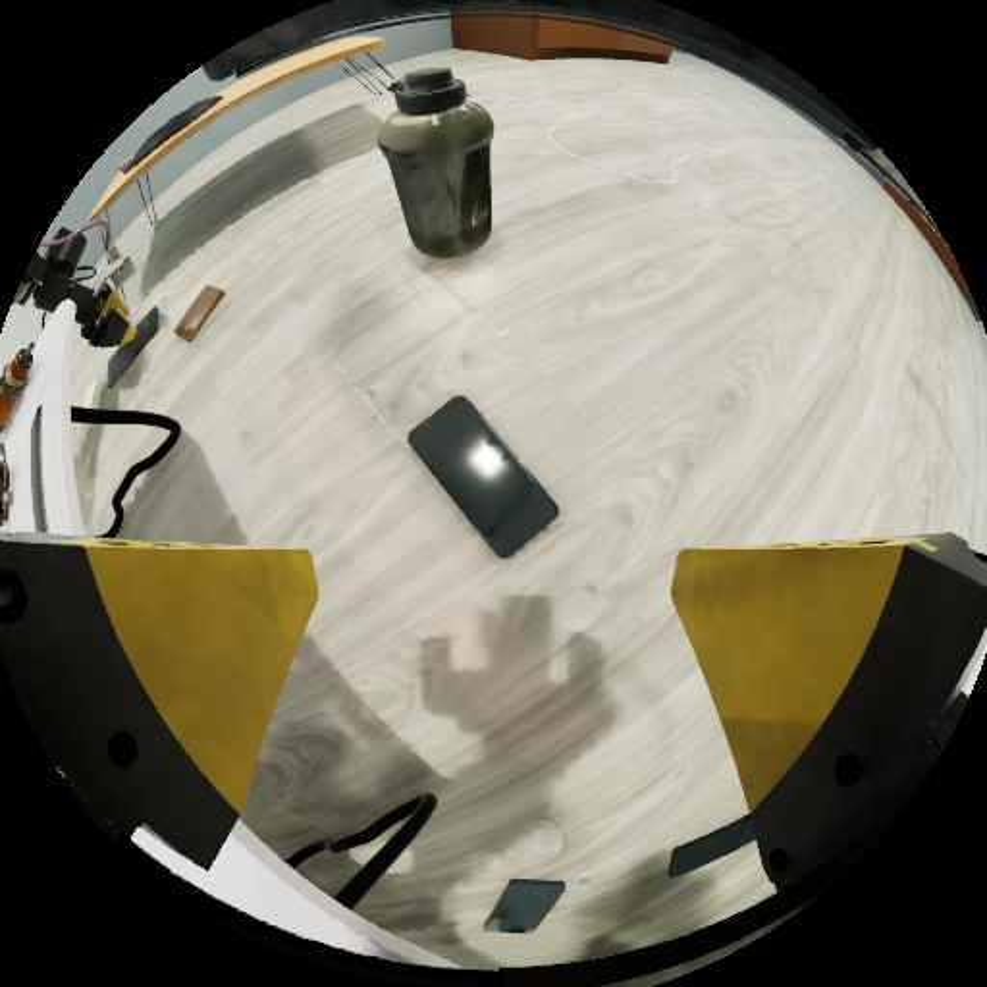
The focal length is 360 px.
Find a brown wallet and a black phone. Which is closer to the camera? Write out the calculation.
Brown wallet: pixel (187, 328), depth ≈ 35.9 cm
Black phone: pixel (527, 506), depth ≈ 31.3 cm
Comparison: 31.3 < 35.9
Closer: black phone
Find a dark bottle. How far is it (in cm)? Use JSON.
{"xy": [440, 222], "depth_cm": 30.2}
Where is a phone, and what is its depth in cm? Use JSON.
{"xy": [519, 891], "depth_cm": 23.9}
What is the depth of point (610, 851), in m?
0.26
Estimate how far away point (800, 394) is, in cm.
33.8
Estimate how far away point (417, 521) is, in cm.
32.3
